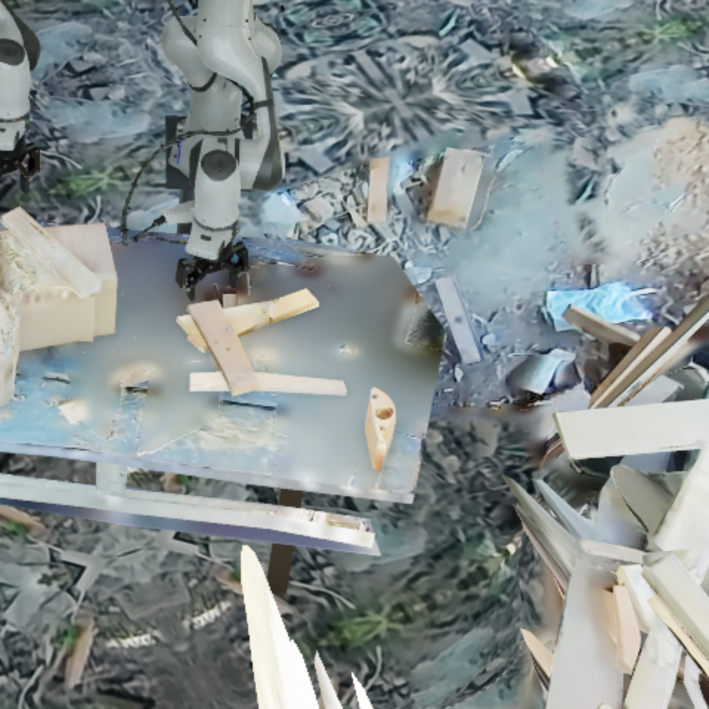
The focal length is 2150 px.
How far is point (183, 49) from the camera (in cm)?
452.3
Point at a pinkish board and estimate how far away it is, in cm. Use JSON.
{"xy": [225, 343], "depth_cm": 440.3}
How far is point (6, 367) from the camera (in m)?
4.20
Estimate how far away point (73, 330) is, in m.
4.38
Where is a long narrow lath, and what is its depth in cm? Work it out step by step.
Position in the image: (333, 386)
Edge pixels: (258, 381), (345, 386)
Apparent size = sqrt((345 - 258)^2 + (386 - 381)^2) = 87 px
True size: about 17.7 cm
Depth = focal length * true size / apparent size = 2150 * 17.7 / 87 = 437.4 cm
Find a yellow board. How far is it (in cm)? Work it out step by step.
Position in the image: (240, 319)
Edge pixels: (230, 323), (318, 301)
Apparent size = sqrt((318 - 230)^2 + (323 - 301)^2) = 91 px
True size: about 20.0 cm
Depth = focal length * true size / apparent size = 2150 * 20.0 / 91 = 472.5 cm
